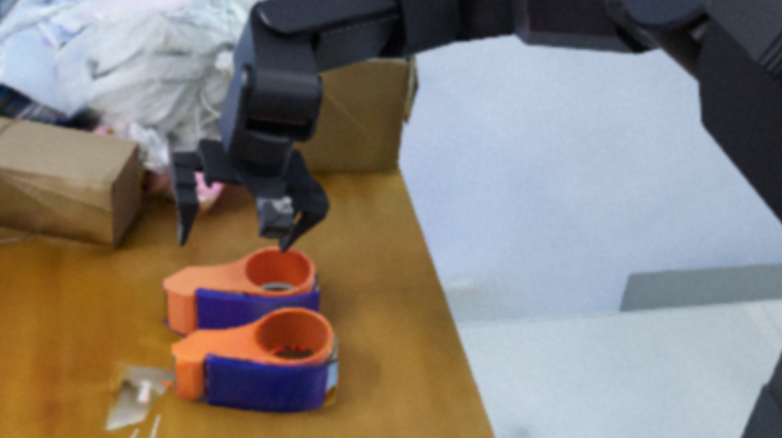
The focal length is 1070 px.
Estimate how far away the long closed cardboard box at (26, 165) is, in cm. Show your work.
Real span ≈ 12.0 cm
Opposite edges: (15, 228), (34, 122)
Span in the image = √((34 - 15)² + (228 - 122)²) = 108 px
Depth = focal length · real span / span in the image = 1070 · 12.0 / 108 = 118.9 cm
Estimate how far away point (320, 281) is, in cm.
118.5
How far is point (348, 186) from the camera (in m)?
1.333
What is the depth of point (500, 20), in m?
1.122
